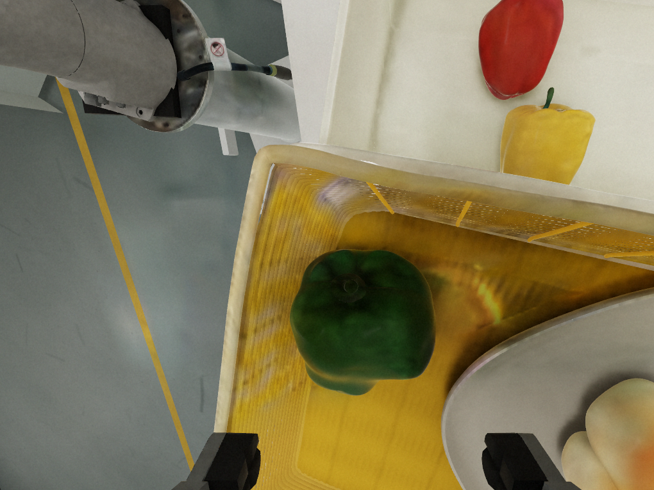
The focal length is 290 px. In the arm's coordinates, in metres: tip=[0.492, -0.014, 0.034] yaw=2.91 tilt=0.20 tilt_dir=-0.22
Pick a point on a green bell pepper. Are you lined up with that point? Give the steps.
Green bell pepper: pixel (338, 329)
Going straight down, the gripper lands at: (383, 365)
Error right in the picture ≈ -0.021 m
Error up in the picture ≈ 0.021 m
Picture right, in the arm's axes = (cos(yaw), sin(yaw)) = (cos(2.91), sin(2.91)) = (-0.973, 0.230)
Picture up, in the arm's axes = (-sin(yaw), cos(yaw)) = (-0.230, -0.973)
Move = error right × picture right + error up × picture up = -0.021 × (-0.973, 0.230) + 0.021 × (-0.230, -0.973) = (0.016, -0.025) m
New position = tip + move = (0.492, -0.014) + (0.016, -0.025) = (0.508, -0.039) m
Length of the move = √(0.016² + (-0.025)²) = 0.030 m
Lined up (within 0.02 m)? 0.030 ≥ 0.02, so no
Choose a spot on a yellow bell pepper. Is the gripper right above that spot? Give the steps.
Yellow bell pepper: pixel (526, 129)
Going straight down, the gripper lands at: (383, 365)
Error right in the picture ≈ 0.103 m
Error up in the picture ≈ 0.124 m
Picture right, in the arm's axes = (cos(yaw), sin(yaw)) = (cos(2.91), sin(2.91)) = (-0.973, 0.230)
Picture up, in the arm's axes = (-sin(yaw), cos(yaw)) = (-0.230, -0.973)
Move = error right × picture right + error up × picture up = 0.103 × (-0.973, 0.230) + 0.124 × (-0.230, -0.973) = (-0.129, -0.097) m
New position = tip + move = (0.492, -0.014) + (-0.129, -0.097) = (0.363, -0.111) m
Length of the move = √((-0.129)² + (-0.097)²) = 0.161 m
Lined up (within 0.02 m)? 0.161 ≥ 0.02, so no
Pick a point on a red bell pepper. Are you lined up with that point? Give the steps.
Red bell pepper: pixel (519, 56)
Going straight down, the gripper lands at: (383, 365)
Error right in the picture ≈ 0.092 m
Error up in the picture ≈ 0.184 m
Picture right, in the arm's axes = (cos(yaw), sin(yaw)) = (cos(2.91), sin(2.91)) = (-0.973, 0.230)
Picture up, in the arm's axes = (-sin(yaw), cos(yaw)) = (-0.230, -0.973)
Move = error right × picture right + error up × picture up = 0.092 × (-0.973, 0.230) + 0.184 × (-0.230, -0.973) = (-0.132, -0.158) m
New position = tip + move = (0.492, -0.014) + (-0.132, -0.158) = (0.360, -0.172) m
Length of the move = √((-0.132)² + (-0.158)²) = 0.206 m
Lined up (within 0.02 m)? 0.206 ≥ 0.02, so no
